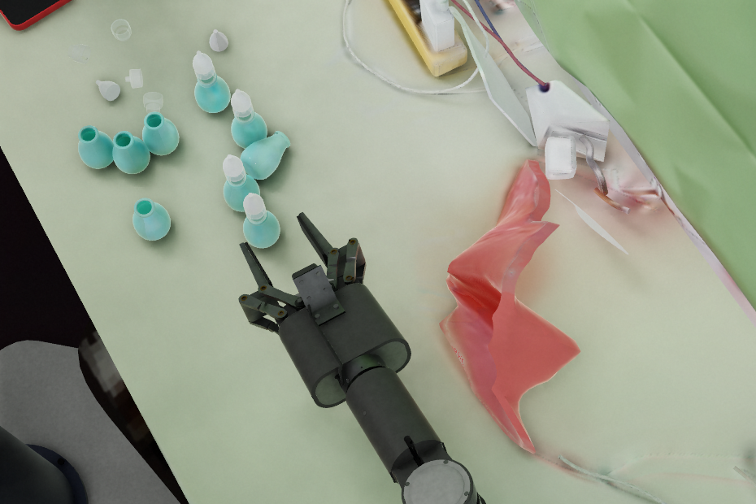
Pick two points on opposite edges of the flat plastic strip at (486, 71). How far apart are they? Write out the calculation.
Actual span ≈ 16.5 cm
Edge pixels: (448, 8), (532, 145)
Span in the image = sqrt((532 - 448)^2 + (145 - 8)^2) = 161 px
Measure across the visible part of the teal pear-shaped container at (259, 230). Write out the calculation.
Actual span ≈ 3.7 cm
Edge pixels: (244, 236), (279, 224)
Span in the image = sqrt((279 - 244)^2 + (236 - 224)^2) = 37 px
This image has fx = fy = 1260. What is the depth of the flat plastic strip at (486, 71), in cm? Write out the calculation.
Distance from the camera = focal length * actual span / span in the image = 1260 * 16.5 / 161 = 129.1 cm
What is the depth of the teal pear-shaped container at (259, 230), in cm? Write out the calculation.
Distance from the camera = focal length * actual span / span in the image = 1260 * 3.7 / 37 = 126.0 cm
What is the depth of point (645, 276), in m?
1.271
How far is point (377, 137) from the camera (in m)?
1.328
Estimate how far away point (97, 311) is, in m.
1.262
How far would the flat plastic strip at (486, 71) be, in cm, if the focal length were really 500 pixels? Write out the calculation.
Distance from the camera = focal length * actual span / span in the image = 500 * 16.5 / 161 = 51.2 cm
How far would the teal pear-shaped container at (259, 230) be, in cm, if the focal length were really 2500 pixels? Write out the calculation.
Distance from the camera = focal length * actual span / span in the image = 2500 * 3.7 / 37 = 250.0 cm
